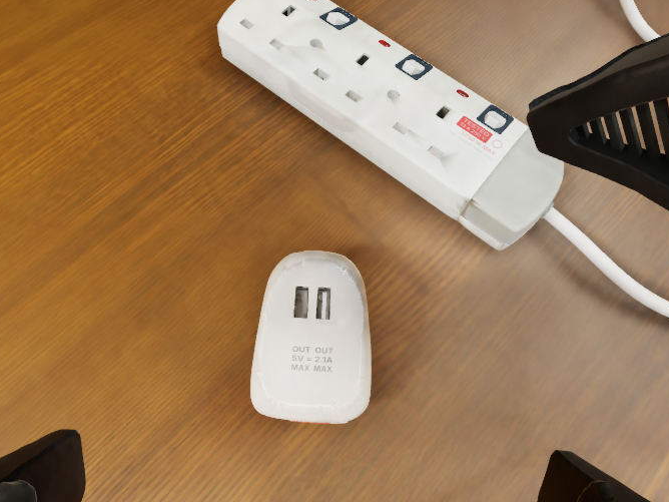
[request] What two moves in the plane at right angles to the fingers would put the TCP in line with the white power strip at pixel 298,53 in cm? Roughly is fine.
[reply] Left by 2cm, up by 7cm
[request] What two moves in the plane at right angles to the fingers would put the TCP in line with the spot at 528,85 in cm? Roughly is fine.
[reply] Right by 12cm, up by 5cm
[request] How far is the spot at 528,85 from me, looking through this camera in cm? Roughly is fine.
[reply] 32cm
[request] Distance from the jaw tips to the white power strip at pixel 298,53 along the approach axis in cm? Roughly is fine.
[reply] 23cm
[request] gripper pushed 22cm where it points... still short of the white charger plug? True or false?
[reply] False
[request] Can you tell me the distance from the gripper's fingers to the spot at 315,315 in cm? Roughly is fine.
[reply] 11cm
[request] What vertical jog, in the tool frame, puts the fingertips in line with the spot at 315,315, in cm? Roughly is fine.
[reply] Down by 3cm
